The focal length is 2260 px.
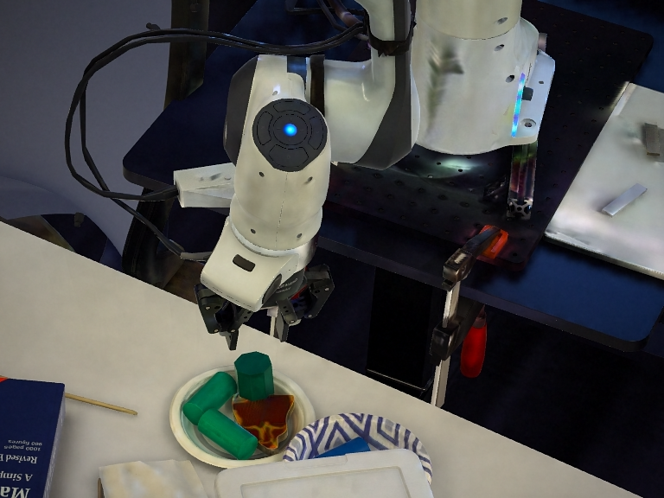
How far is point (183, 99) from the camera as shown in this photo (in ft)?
8.35

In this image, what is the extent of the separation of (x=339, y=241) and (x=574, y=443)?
3.774 feet

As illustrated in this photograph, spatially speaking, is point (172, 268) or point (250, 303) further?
point (172, 268)

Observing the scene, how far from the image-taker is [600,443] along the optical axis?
342.9 centimetres

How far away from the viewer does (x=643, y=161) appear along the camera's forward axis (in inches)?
98.14

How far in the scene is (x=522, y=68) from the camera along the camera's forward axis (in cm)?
238.7

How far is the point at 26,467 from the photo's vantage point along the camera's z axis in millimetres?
2243

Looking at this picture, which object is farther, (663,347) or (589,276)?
(663,347)

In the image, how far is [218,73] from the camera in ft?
8.47

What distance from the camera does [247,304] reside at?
212.0 cm

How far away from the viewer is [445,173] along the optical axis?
8.045 ft

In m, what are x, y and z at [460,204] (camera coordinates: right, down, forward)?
(0.137, -0.048, 2.414)

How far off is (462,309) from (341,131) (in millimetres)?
334

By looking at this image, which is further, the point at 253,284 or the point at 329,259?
the point at 329,259

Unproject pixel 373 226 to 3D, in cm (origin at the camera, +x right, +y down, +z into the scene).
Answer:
(4.4, -2.3, 239.7)

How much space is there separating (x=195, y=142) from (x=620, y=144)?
471 millimetres

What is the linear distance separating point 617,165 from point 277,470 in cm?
58.0
